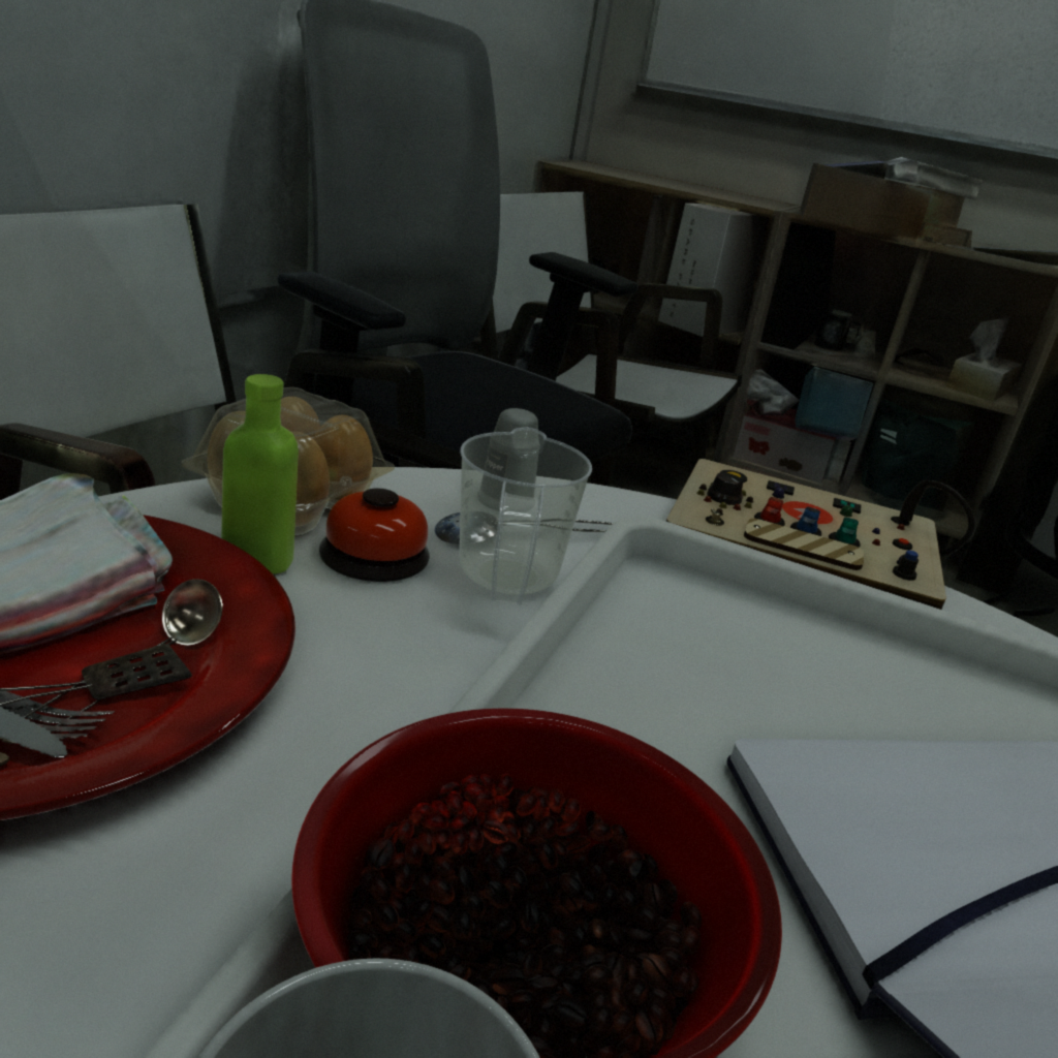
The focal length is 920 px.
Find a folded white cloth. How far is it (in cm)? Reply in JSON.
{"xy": [67, 564], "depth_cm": 48.5}
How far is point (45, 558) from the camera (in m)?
0.485
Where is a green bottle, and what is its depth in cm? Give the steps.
Position in the image: (256, 511)
Edge pixels: (223, 472), (297, 474)
Span in pixels = sqrt((297 - 223)^2 + (474 - 472)^2) = 74 px
Actual span: about 4.2 cm
Depth = focal length * actual span / span in pixels = 920 * 4.2 / 74 = 52.2 cm
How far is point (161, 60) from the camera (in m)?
1.354
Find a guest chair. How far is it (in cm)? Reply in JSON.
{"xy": [667, 409], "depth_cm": 210.2}
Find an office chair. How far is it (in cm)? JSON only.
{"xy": [366, 279], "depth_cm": 166.5}
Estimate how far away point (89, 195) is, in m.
1.318
